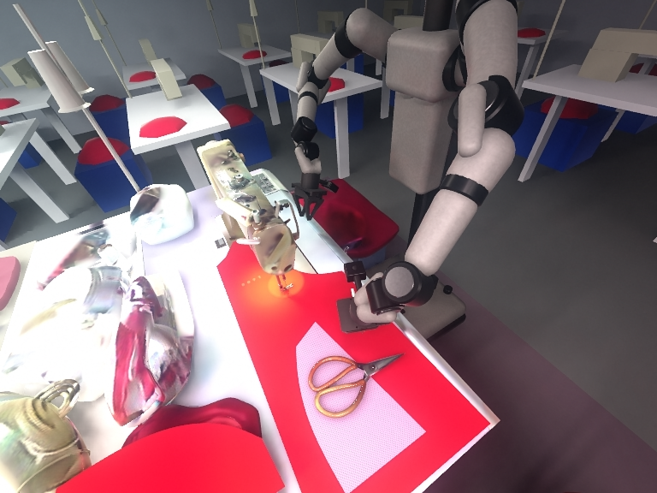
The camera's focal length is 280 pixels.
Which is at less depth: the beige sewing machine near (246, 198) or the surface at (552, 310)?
The beige sewing machine near (246, 198).

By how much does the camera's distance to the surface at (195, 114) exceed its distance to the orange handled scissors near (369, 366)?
131.1 centimeters.

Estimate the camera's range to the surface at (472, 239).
191.6 centimeters.

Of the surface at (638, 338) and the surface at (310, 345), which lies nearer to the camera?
The surface at (310, 345).

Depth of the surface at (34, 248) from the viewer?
98.2 centimeters.

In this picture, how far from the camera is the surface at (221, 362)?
63.4 centimeters.

